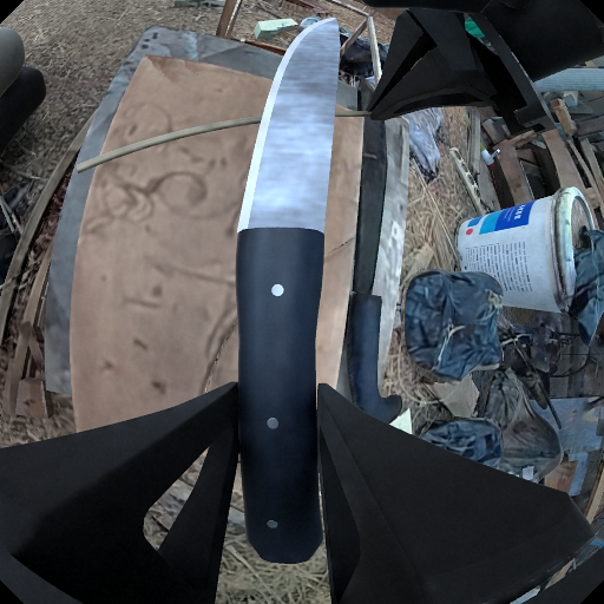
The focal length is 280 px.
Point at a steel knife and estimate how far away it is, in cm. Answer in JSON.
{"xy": [291, 501], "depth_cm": 7.1}
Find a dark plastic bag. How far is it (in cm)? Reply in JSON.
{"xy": [438, 320], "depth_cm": 46.9}
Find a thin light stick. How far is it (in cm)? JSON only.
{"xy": [104, 159], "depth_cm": 8.5}
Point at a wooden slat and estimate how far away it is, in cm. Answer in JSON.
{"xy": [20, 367], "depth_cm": 22.3}
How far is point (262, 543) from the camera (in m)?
0.070
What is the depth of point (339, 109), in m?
0.197
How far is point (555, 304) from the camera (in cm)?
44.5
